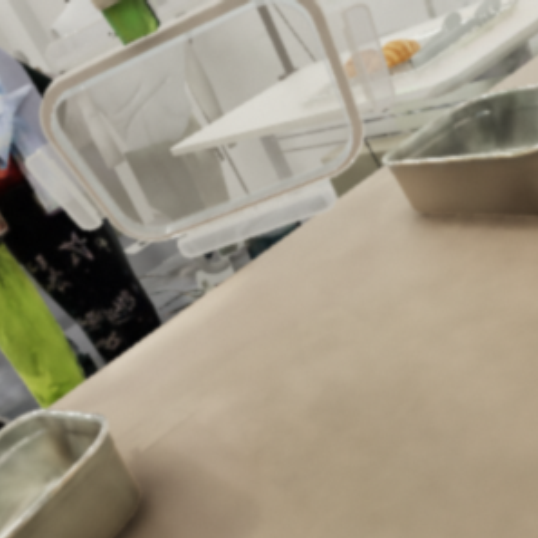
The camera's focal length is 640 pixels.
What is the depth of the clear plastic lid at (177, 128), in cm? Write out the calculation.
Actual size ≈ 20.4 cm
Opposite edges: (42, 128), (364, 128)
Size in pixels = 364 − 42 = 322 px
Depth = focal length × actual size ÷ size in pixels = 640 × 20.4 ÷ 322 = 40.5 cm
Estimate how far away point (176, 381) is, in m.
0.520
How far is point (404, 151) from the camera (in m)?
0.580
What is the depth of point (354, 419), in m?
0.364
